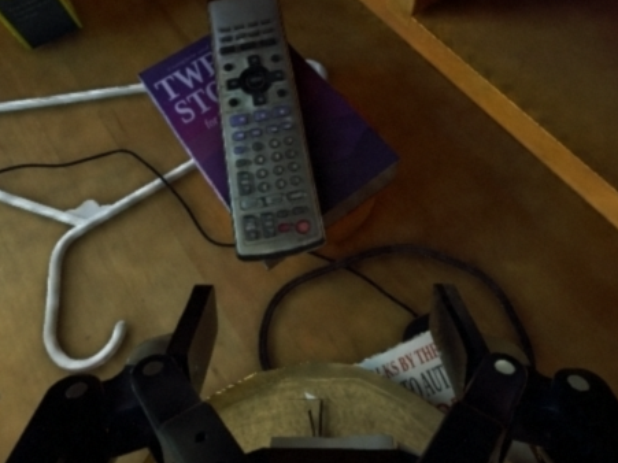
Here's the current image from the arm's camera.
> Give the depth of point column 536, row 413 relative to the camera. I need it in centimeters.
12.4 centimeters
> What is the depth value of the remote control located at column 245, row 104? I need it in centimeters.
27.9 centimeters
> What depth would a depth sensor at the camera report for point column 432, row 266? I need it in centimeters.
33.8 centimeters
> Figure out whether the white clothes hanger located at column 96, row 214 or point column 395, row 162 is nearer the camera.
point column 395, row 162
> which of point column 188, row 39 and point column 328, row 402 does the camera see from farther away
point column 188, row 39
